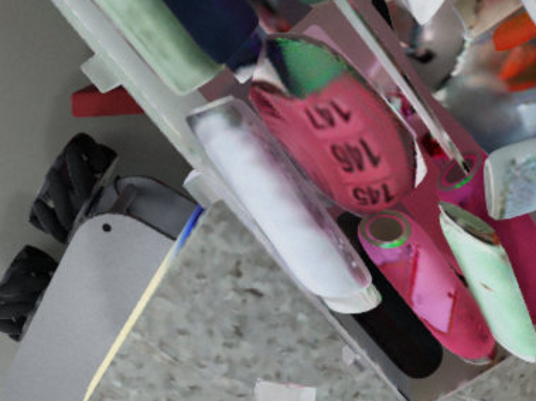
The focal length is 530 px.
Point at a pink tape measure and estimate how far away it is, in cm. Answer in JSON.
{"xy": [382, 170], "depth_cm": 11.1}
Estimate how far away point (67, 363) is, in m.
0.722
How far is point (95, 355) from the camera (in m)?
0.717
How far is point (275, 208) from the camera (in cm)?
12.1
